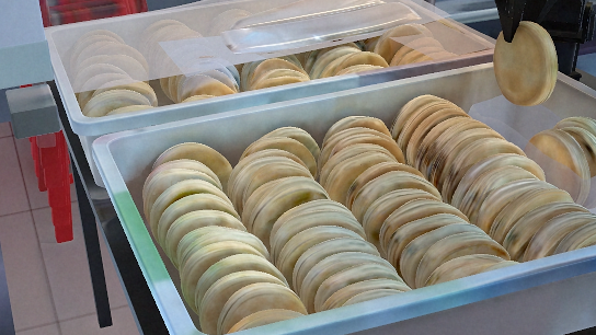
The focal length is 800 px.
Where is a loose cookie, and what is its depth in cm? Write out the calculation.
Location: (538, 72)
Edges: (525, 20), (525, 105)
Size in the image = 105 - 20 = 85 px
Real size ≈ 9.6 cm
Depth = focal length · real size / size in the image = 800 · 9.6 / 85 = 90.4 cm
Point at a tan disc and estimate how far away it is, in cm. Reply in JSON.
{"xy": [516, 251], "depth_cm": 76.6}
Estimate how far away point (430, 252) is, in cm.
74.2
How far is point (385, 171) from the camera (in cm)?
85.9
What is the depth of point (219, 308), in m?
0.708
